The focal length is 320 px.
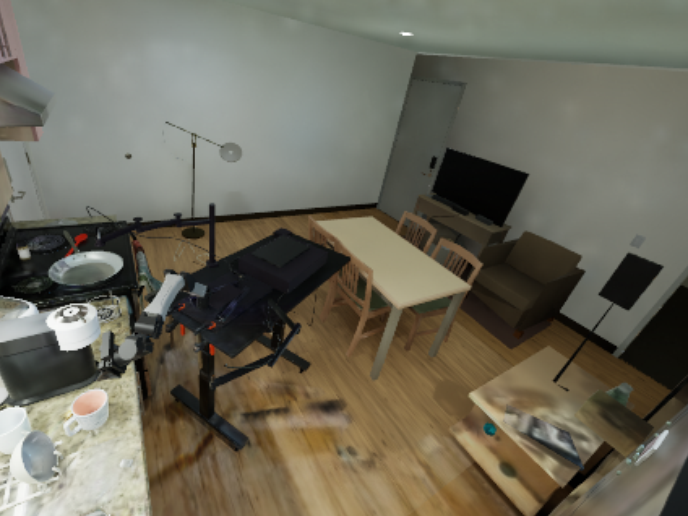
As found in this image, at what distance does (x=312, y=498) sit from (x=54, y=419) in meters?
1.35

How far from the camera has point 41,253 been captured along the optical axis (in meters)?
1.60

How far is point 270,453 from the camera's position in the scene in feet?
6.35

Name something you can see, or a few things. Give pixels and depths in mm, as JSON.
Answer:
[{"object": "dish", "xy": [33, 463], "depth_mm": 877}, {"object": "patterned mug", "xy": [96, 414], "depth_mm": 987}, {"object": "pan", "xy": [96, 275], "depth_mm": 1545}]

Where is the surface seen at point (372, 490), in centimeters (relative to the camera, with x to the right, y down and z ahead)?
(12.3, 132.4, 191.2)

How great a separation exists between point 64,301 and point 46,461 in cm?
77.0

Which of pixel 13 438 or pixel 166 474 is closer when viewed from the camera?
pixel 13 438

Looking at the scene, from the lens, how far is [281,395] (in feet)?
7.47

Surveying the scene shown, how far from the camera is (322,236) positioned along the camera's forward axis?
2.75m

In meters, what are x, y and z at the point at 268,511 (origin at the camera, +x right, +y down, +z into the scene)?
(-0.429, 1.319, 1.695)

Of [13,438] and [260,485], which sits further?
[260,485]

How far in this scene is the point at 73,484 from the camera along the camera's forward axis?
0.89m

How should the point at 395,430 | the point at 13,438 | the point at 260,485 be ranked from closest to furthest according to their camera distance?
the point at 13,438
the point at 260,485
the point at 395,430

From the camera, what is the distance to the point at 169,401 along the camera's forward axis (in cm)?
203.8

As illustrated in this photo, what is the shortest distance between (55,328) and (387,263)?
82.14 inches

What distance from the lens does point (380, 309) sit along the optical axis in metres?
2.65

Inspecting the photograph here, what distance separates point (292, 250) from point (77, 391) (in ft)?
4.18

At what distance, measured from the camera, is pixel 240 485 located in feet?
5.76
